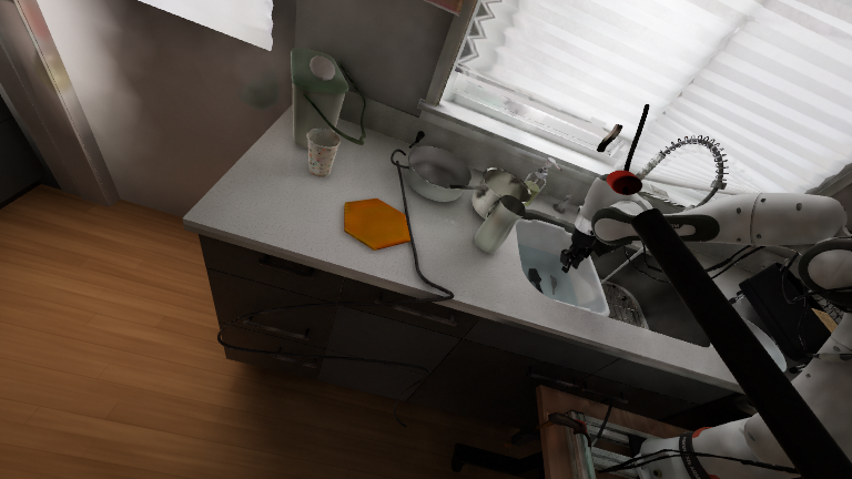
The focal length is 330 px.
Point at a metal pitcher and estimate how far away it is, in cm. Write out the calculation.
Location: (490, 233)
Opposite edges: (479, 248), (517, 198)
Apparent size = sqrt((517 - 479)^2 + (248 - 198)^2) = 63 px
True size: about 17.8 cm
Depth = focal length * true size / apparent size = 330 * 17.8 / 63 = 93.2 cm
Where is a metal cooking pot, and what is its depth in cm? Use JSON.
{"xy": [498, 181], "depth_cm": 115.1}
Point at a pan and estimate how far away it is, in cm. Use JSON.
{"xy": [423, 161], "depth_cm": 118.4}
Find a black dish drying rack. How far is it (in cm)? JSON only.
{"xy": [800, 358], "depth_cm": 102.8}
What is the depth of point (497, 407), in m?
1.348
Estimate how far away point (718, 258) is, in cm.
146.0
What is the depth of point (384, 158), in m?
1.138
